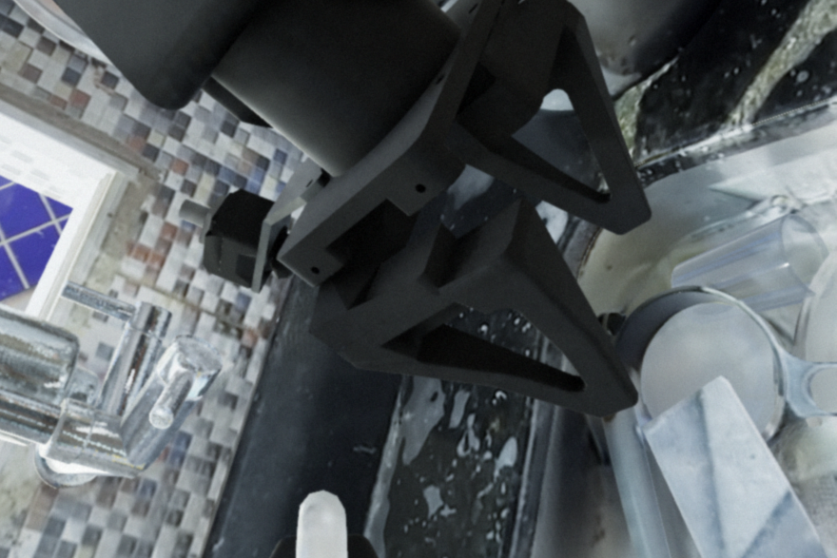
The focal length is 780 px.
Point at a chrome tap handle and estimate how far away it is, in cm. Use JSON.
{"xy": [176, 368], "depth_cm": 33.3}
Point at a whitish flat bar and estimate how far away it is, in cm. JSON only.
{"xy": [697, 433], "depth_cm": 44.2}
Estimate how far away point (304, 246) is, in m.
0.206
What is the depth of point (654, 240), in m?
0.524
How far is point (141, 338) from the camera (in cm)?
41.9
